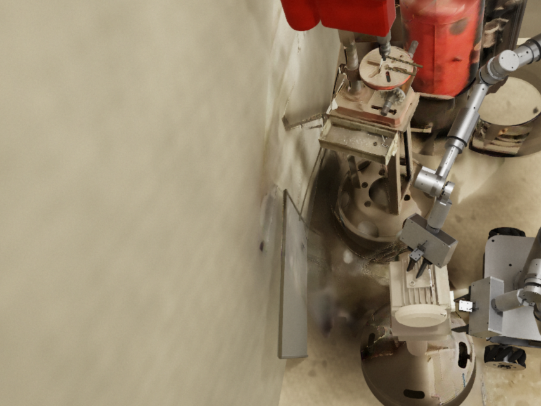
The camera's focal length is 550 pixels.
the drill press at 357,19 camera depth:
6.0 ft
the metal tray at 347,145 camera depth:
7.5 ft
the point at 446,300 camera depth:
5.4 ft
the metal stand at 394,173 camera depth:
8.2 ft
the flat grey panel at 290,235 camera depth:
8.5 ft
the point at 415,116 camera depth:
10.6 ft
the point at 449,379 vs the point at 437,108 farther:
the point at 437,108
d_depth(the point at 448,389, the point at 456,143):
3.1 ft
